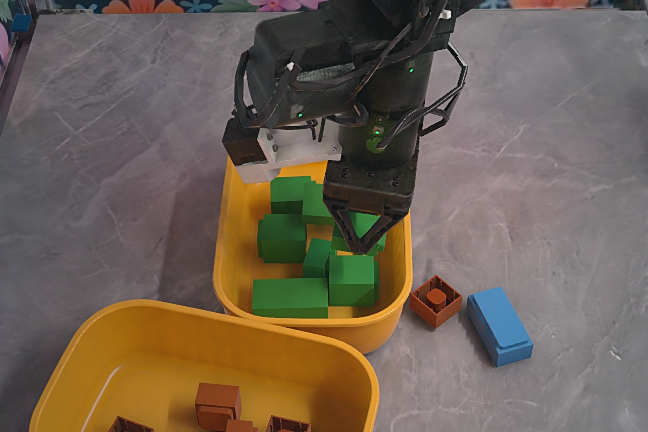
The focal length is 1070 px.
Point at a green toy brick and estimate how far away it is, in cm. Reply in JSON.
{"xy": [363, 276], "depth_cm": 91.3}
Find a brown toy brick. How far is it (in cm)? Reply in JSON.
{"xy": [429, 307], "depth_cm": 91.6}
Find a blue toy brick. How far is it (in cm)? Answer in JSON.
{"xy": [501, 317], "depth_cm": 89.3}
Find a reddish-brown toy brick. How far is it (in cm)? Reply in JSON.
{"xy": [221, 401], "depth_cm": 82.4}
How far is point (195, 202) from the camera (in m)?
1.03
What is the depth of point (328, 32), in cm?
70.4
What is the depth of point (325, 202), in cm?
80.4
